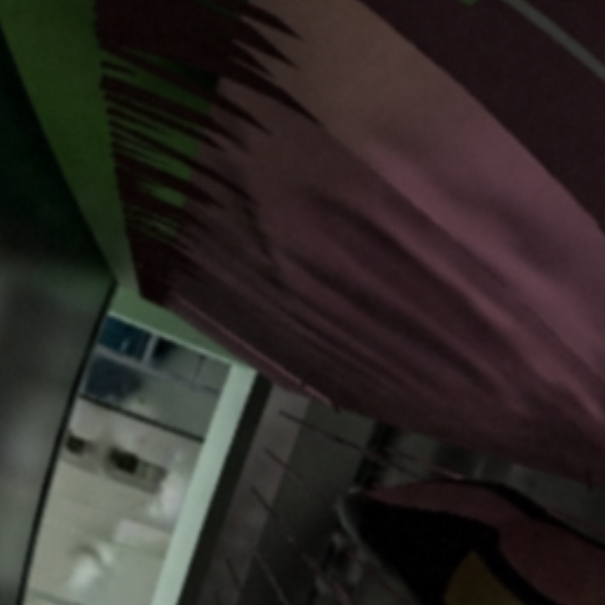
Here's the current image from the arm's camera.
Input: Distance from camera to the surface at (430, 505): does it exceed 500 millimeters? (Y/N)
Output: N
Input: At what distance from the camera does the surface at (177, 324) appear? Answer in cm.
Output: ~78.5 centimeters
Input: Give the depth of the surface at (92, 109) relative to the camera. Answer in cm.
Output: ~14.1 centimeters
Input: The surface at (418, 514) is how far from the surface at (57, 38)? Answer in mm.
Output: ~237 millimeters
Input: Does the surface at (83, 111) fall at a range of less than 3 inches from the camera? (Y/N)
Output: N
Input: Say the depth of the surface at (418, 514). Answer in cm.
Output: ~23.0 centimeters
